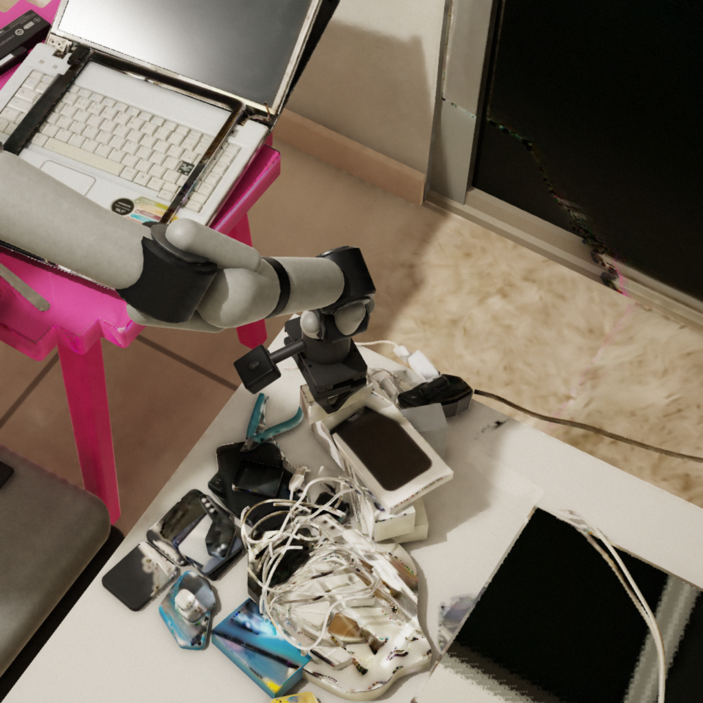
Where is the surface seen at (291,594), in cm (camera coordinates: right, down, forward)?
(-6.9, 28.0, 207.5)

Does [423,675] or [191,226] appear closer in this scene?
[191,226]

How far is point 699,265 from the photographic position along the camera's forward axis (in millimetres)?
2684

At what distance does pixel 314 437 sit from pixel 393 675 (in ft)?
1.14

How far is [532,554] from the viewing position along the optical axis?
7.044 ft

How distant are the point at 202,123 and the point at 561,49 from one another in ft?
1.81

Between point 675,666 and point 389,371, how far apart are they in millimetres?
530

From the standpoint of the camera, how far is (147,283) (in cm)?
169.9

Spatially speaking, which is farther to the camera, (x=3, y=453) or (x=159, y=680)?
(x=3, y=453)

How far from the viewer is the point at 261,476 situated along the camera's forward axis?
2195mm

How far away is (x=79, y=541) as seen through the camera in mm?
2301

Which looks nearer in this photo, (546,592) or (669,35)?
(546,592)

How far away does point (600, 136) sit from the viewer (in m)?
2.60

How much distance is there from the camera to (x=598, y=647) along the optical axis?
207.8 centimetres

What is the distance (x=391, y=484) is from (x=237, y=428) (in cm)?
25.4

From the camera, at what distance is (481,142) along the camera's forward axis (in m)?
2.75

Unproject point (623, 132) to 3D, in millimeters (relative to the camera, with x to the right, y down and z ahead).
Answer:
(388, -313, 2570)
